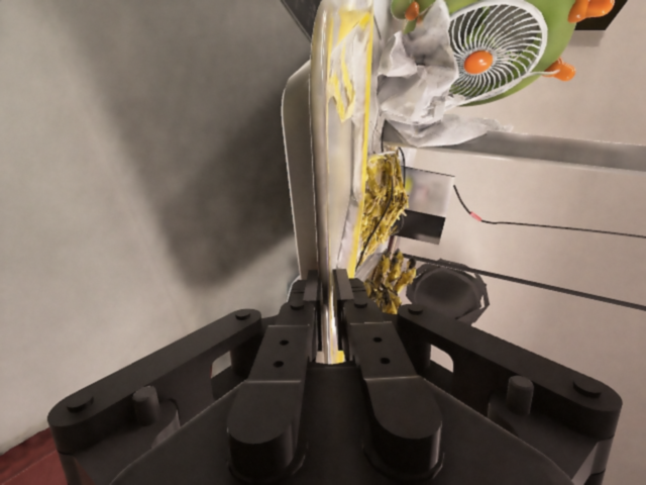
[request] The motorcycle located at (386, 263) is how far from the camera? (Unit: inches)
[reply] 28.9 inches
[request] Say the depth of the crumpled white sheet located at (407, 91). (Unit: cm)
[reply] 46.4 centimeters
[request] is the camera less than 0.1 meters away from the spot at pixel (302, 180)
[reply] No
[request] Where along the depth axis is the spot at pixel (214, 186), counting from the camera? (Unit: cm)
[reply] 20.5 centimeters
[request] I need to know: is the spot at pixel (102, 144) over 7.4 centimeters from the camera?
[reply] Yes
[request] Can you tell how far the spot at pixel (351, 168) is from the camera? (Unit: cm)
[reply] 45.4 centimeters
